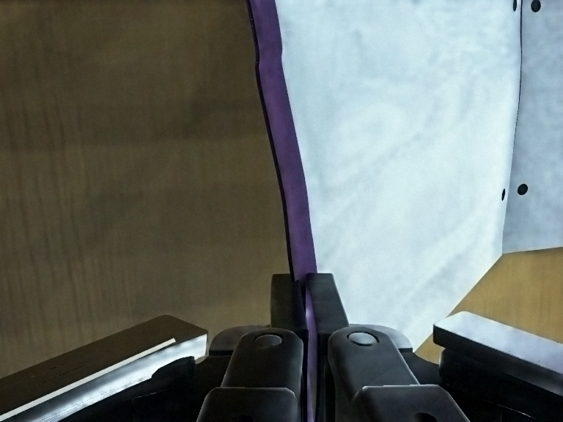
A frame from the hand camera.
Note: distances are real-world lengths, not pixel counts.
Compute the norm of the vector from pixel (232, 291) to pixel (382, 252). around 13 centimeters
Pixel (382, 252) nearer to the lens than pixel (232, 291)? yes
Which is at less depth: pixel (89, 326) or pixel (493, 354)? pixel (493, 354)
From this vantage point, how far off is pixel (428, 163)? around 22 centimeters
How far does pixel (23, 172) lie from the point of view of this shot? around 26 centimeters
